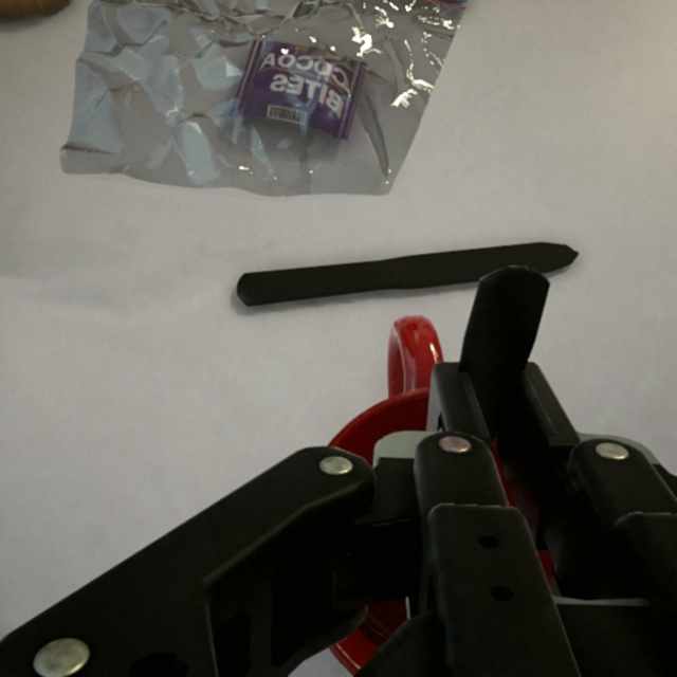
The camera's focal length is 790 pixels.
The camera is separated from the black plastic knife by 356 mm.
